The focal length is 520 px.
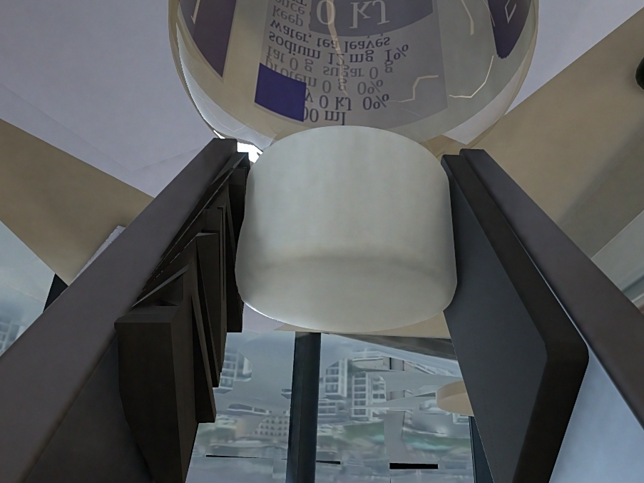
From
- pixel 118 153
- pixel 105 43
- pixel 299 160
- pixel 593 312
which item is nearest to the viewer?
pixel 593 312

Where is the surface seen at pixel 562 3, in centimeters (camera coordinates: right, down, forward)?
(14.1, -14.0, 30.0)

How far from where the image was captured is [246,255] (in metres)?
0.063

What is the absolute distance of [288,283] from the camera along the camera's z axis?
65 mm

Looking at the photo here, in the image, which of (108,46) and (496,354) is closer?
(496,354)

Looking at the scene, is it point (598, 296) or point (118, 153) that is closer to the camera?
point (598, 296)

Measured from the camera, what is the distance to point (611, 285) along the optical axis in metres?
0.045

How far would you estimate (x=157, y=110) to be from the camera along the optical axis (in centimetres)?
39.5

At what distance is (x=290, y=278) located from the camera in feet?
0.209

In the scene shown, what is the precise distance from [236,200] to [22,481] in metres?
0.044

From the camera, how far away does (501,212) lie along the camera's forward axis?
2.36 inches

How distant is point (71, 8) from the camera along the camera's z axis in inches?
12.39

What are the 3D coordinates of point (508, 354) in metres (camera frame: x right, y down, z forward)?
(0.017, 0.010, 0.047)

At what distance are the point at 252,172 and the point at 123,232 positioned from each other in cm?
2.4

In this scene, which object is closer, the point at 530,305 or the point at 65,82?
the point at 530,305

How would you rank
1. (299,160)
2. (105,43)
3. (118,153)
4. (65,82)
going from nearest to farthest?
(299,160)
(105,43)
(65,82)
(118,153)

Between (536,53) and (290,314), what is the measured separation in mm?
325

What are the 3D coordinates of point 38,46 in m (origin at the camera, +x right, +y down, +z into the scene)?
(-0.188, -0.129, 0.343)

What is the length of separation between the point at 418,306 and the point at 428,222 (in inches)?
0.53

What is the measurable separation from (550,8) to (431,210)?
301 millimetres

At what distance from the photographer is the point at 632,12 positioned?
0.303 m

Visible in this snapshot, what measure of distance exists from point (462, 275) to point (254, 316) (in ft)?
2.427

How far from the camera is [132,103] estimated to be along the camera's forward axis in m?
0.388
